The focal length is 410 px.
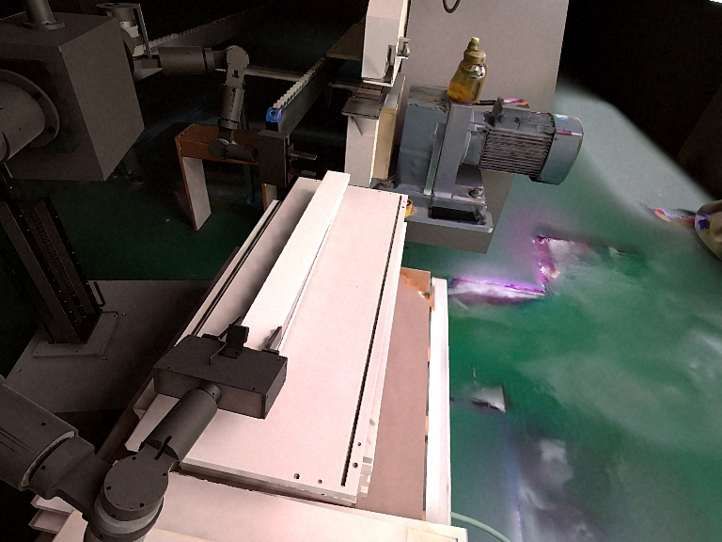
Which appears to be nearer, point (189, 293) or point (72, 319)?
point (72, 319)

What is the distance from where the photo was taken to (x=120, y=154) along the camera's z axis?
906 millimetres

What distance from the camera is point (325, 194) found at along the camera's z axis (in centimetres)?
100.6

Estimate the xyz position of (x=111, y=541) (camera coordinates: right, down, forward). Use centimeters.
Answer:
(-23.9, 25.9, 38.8)

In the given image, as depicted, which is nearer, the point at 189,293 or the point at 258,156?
the point at 258,156

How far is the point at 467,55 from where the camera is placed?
1.373 metres

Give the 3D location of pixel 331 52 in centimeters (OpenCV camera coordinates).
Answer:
(-13.9, -102.5, 190.0)

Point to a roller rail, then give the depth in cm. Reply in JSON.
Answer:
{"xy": [303, 90], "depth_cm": 152.8}

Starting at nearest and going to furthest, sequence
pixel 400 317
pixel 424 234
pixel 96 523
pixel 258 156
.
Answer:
pixel 96 523 → pixel 400 317 → pixel 258 156 → pixel 424 234

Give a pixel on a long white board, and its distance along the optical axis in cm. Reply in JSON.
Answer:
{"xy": [263, 310], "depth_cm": 70.8}

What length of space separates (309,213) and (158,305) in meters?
0.815

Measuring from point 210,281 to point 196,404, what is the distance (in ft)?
3.740

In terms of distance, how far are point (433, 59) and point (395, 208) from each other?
96.3 cm

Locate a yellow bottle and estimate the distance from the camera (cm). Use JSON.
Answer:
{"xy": [474, 66], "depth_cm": 136.3}

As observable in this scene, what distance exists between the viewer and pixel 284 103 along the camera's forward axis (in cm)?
135.4

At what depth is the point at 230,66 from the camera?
1.198 metres

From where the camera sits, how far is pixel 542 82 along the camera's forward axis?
1.712m

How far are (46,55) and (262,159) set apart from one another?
23.20 inches

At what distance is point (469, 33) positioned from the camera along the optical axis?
64.69 inches

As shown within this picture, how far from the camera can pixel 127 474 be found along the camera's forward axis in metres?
0.397
